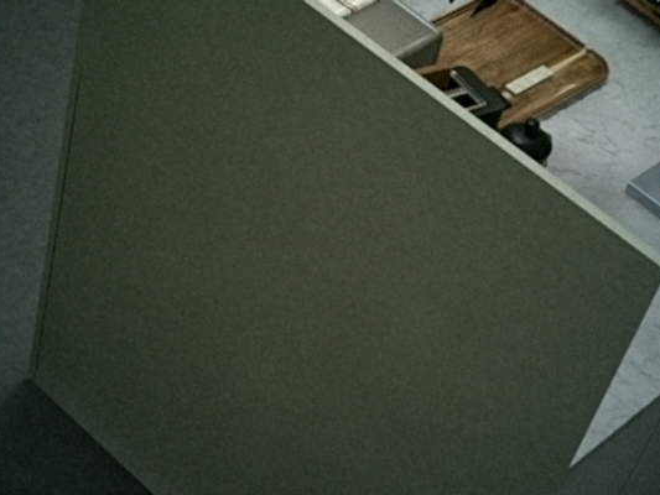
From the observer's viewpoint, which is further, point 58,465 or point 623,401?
point 58,465

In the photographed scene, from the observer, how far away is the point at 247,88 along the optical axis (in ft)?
9.386

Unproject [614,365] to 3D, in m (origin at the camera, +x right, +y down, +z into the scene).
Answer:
(0.421, 0.175, 2.553)

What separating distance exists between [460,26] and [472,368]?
3.281 ft

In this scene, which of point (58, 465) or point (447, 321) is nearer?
point (447, 321)

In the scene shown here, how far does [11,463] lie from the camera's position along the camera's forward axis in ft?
11.760

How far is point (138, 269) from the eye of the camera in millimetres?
3299

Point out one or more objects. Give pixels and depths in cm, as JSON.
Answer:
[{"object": "white bar", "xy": [531, 81], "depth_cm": 343.1}]

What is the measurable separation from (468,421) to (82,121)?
0.948m

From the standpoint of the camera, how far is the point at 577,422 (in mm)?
2656

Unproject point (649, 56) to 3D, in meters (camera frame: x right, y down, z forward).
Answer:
(0.669, -0.401, 3.614)

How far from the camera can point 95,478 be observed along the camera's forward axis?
3604mm

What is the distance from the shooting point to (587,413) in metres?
2.634

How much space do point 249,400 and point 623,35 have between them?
114.5 cm

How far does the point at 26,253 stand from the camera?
4.021 m

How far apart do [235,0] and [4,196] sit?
4.965 feet

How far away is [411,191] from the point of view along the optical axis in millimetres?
2694

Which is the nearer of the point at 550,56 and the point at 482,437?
the point at 482,437
